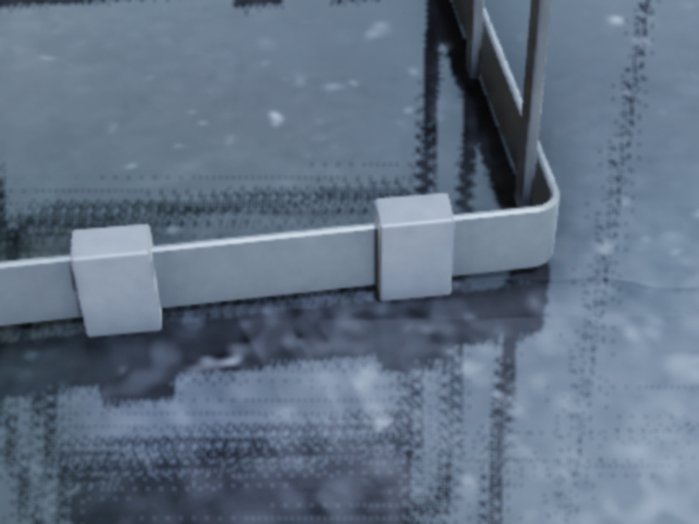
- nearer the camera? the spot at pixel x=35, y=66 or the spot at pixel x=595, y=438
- The spot at pixel x=595, y=438.
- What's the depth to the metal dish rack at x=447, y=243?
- 22.9 centimetres.
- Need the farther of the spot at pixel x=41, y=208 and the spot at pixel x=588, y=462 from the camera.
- The spot at pixel x=41, y=208.
